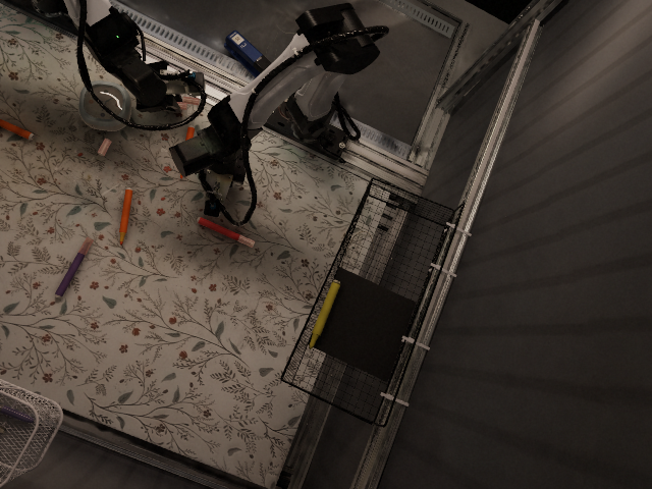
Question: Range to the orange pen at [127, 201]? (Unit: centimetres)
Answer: 107.6 cm

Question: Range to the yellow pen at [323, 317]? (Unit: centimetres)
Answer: 83.9 cm

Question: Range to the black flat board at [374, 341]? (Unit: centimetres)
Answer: 84.5 cm

